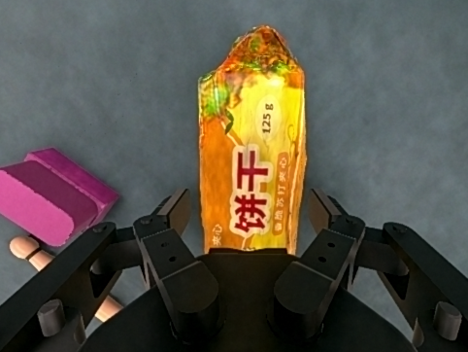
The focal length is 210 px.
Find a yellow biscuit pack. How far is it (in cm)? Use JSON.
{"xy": [266, 102], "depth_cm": 10.0}
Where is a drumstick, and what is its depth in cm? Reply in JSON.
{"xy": [23, 244], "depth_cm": 17.2}
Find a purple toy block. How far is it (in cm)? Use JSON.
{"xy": [41, 190], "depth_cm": 13.3}
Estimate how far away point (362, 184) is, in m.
0.170
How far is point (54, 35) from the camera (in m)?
0.147
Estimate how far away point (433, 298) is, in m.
0.066
